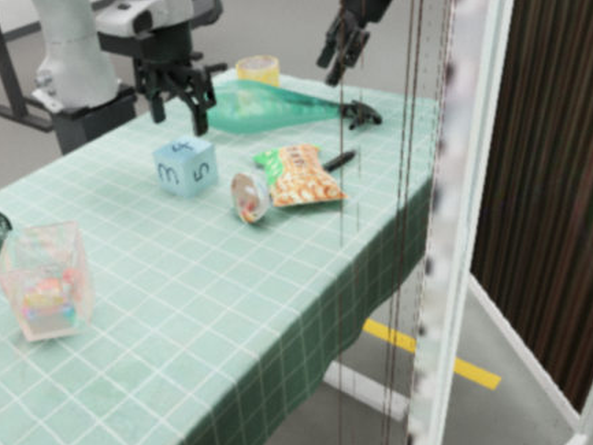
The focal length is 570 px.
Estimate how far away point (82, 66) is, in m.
1.19
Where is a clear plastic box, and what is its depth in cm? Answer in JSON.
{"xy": [39, 282], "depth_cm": 61.0}
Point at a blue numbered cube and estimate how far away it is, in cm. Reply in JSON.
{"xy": [191, 173], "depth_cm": 86.2}
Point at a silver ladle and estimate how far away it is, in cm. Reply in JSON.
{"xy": [248, 186], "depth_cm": 81.3}
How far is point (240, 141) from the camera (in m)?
1.02
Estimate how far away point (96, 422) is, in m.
0.56
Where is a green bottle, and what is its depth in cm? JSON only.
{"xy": [255, 100], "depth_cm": 97.4}
